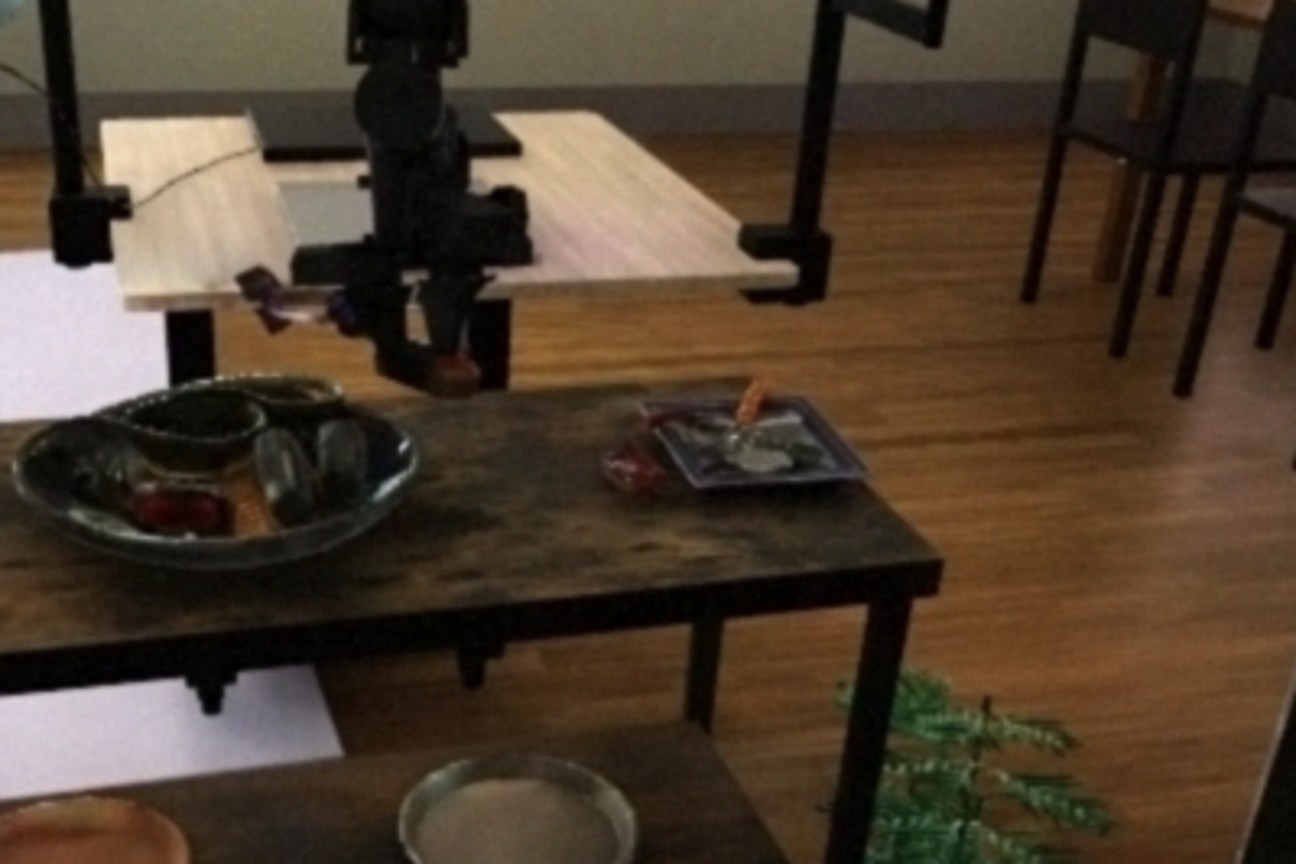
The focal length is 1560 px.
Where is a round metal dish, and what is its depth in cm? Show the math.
Location: (518, 836)
Opposite edges: (399, 834), (639, 834)
Span in pixels = 639 − 399 = 240 px
True span ≈ 20.3 cm
Distance = focal length × true span / span in pixels = 1560 × 20.3 / 240 = 131.9 cm
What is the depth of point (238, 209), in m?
1.799
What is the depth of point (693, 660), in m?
1.488
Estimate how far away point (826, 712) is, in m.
2.292
